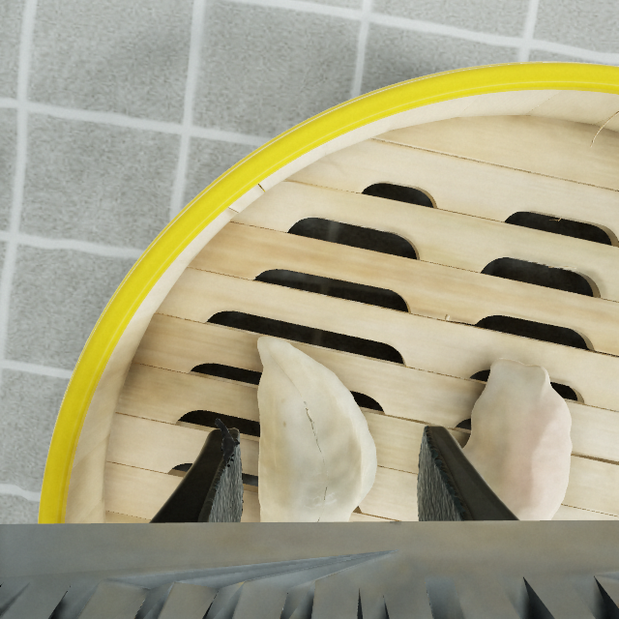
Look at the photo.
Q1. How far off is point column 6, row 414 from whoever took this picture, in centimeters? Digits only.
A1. 21.1

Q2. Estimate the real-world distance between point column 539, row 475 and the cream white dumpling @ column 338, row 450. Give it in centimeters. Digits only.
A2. 4.8

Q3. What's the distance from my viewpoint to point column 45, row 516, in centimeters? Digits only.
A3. 14.5

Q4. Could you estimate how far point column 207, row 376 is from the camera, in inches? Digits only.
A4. 7.3

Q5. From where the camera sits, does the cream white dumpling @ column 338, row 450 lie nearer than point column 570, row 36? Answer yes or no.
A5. yes

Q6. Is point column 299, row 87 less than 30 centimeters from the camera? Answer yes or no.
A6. yes

